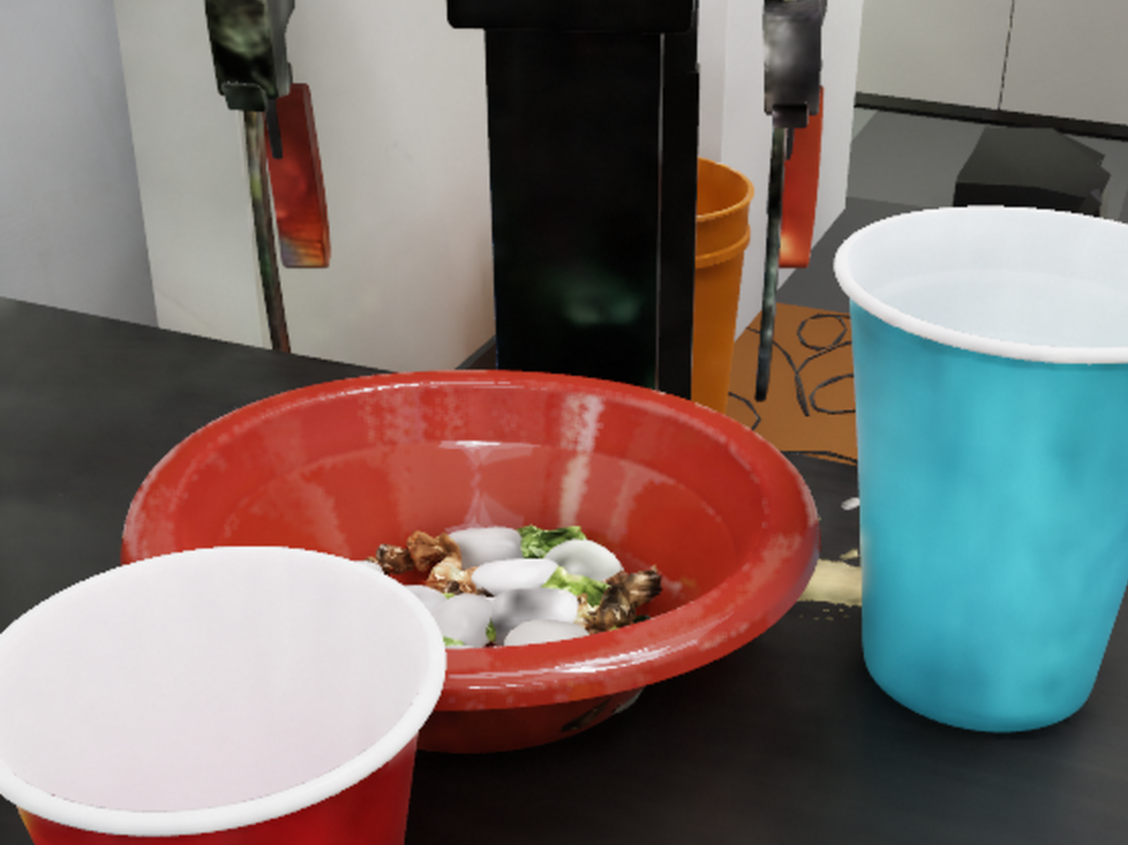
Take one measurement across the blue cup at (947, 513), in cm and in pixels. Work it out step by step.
True size ≈ 13.5 cm
Opposite edges: (879, 684), (1067, 213)
Apparent size = √((1067 - 879)² + (684 - 213)²) = 507 px
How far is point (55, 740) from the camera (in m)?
0.27
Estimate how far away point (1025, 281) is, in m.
0.42
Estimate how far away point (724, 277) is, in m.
1.96
